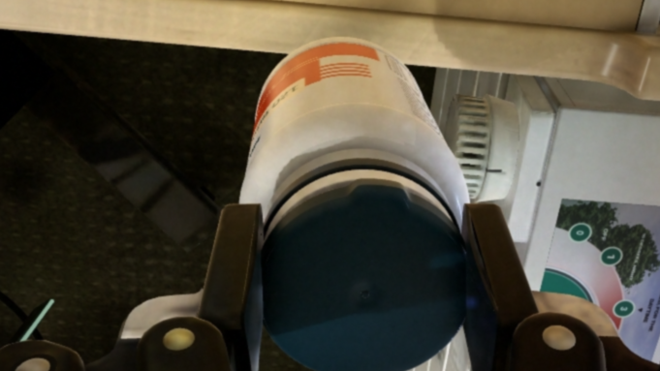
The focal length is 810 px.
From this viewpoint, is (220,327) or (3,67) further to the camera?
(3,67)

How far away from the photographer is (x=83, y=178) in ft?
3.633

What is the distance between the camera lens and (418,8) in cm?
29.4

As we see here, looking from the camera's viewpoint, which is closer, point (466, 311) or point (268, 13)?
point (466, 311)

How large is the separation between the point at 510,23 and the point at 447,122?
0.597 feet

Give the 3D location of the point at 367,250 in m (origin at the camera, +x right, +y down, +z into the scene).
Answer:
(0.007, 0.011, 0.139)

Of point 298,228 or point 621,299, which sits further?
point 621,299

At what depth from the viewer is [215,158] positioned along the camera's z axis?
42.81 inches

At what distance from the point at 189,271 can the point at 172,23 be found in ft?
2.976

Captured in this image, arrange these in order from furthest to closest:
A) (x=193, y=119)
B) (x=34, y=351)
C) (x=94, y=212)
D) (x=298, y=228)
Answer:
(x=94, y=212) > (x=193, y=119) > (x=298, y=228) > (x=34, y=351)

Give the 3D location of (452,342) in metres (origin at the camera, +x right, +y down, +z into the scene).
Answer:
(0.096, 0.124, 0.637)

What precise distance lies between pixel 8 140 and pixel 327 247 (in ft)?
3.411

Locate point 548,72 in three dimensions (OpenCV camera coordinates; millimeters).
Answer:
(81, -42, 300)

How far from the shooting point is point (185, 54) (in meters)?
1.022

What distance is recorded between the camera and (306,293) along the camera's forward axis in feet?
0.469

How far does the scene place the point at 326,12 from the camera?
0.960ft

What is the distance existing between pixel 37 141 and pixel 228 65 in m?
0.283

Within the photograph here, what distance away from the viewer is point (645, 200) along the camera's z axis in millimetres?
426

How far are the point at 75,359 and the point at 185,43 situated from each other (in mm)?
209

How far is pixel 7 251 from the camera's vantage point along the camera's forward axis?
1.165m

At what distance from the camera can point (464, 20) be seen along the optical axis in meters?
0.293

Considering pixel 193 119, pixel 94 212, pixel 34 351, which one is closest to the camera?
pixel 34 351

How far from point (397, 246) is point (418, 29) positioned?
0.170 meters
